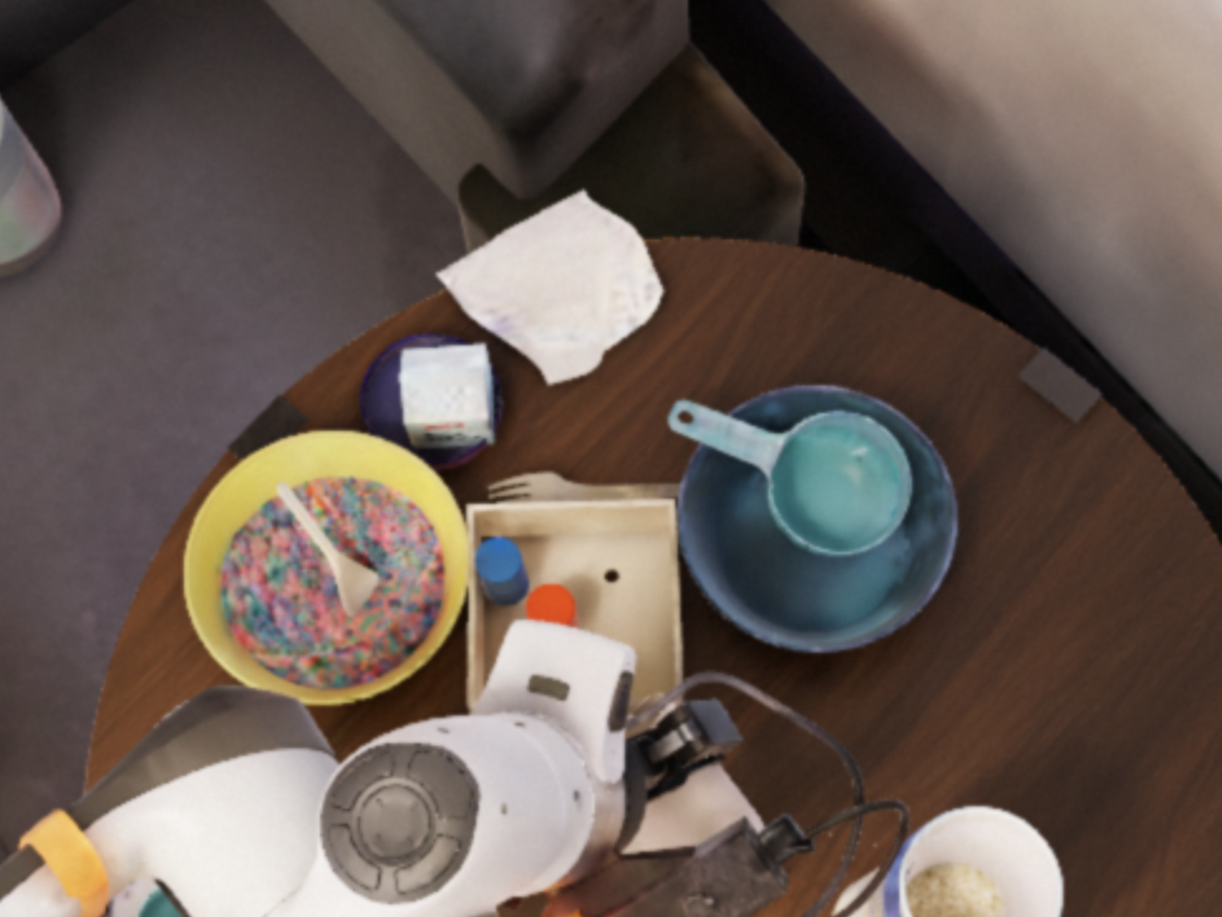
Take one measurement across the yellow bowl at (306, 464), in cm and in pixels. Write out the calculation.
Physical size ≈ 17.6 cm
Edges: (194, 522), (461, 611)
Apparent size = sqrt((461 - 194)^2 + (611 - 522)^2) = 281 px
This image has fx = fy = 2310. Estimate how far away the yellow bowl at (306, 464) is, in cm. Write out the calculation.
Depth = focal length * physical size / apparent size = 2310 * 17.6 / 281 = 144.7 cm
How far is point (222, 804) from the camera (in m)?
1.040
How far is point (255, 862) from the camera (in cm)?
103.3
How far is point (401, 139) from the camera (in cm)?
232.7
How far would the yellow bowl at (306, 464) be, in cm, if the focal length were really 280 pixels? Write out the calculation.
Depth = focal length * physical size / apparent size = 280 * 17.6 / 281 = 17.5 cm
